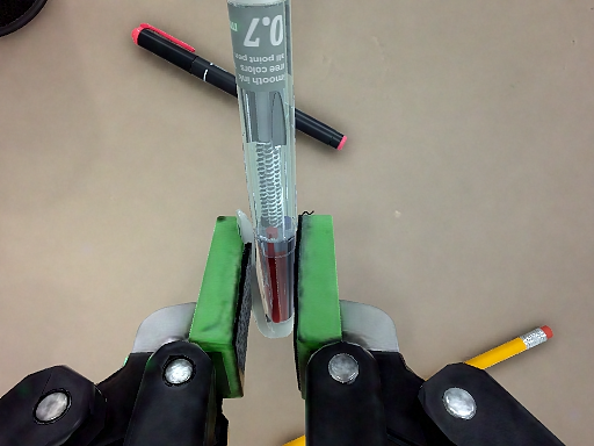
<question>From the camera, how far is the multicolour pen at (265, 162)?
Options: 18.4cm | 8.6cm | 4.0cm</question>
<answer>8.6cm</answer>
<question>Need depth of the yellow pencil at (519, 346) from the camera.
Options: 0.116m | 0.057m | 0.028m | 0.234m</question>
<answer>0.234m</answer>
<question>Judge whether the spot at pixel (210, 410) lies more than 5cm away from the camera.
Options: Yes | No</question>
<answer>Yes</answer>
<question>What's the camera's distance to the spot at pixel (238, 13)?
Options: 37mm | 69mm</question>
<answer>69mm</answer>
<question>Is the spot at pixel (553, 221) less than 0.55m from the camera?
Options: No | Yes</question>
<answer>Yes</answer>
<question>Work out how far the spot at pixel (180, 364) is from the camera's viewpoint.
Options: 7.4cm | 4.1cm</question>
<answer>7.4cm</answer>
